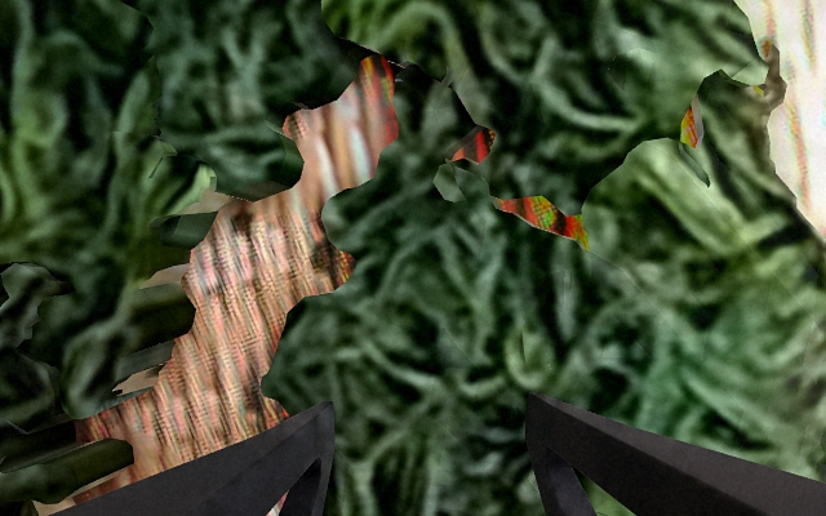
Question: left or right to line up w/ the spot at pixel (x=629, y=30)?
Answer: right

Question: What lateral offset separates the spot at pixel (x=58, y=372) from the gripper's fingertips (centimetres)?
Answer: left by 10.6

Question: left/right distance from the fingertips to the spot at pixel (x=649, y=243)
Answer in centimetres.
Answer: right by 6.3

Question: How far does the camera sit from the spot at pixel (x=629, y=30) (centimetres)? Just the number.
Answer: 10.1

Question: How much more forward travel do the fingers need to be level with the spot at pixel (x=649, y=243) (centimetres)? Just the number.
Answer: 1.3

